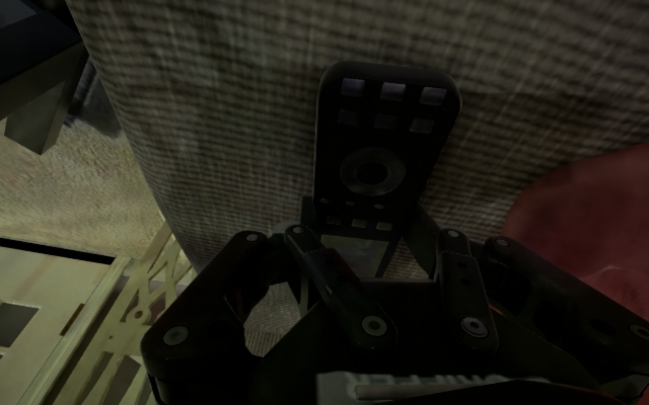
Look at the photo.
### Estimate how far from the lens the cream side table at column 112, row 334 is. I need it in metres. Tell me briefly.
0.574 meters from the camera.

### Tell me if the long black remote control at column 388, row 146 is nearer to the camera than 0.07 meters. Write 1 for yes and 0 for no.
0

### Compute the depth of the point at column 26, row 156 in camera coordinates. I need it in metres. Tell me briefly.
Somewhere near 0.805 meters.

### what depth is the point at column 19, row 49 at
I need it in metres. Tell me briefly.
I'd say 0.359 meters.

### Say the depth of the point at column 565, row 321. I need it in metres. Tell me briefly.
0.090 meters or so.

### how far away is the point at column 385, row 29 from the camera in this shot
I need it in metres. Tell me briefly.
I'd estimate 0.109 meters.

